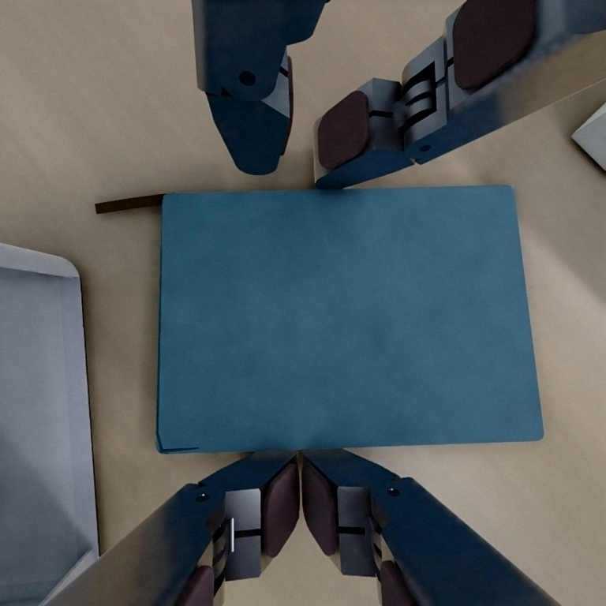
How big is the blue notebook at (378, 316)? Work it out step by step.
True size ≈ 21.5 cm
Endpoints: (158, 324), (529, 311)
Apparent size = sqrt((529 - 158)^2 + (324 - 311)^2) = 371 px
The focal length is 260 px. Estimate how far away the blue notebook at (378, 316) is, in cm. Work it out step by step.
Depth = focal length * true size / apparent size = 260 * 21.5 / 371 = 15.1 cm
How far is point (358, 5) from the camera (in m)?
0.173
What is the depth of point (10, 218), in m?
0.166
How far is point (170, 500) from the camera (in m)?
0.100
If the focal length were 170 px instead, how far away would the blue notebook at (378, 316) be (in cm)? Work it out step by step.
Depth = focal length * true size / apparent size = 170 * 21.5 / 371 = 9.9 cm
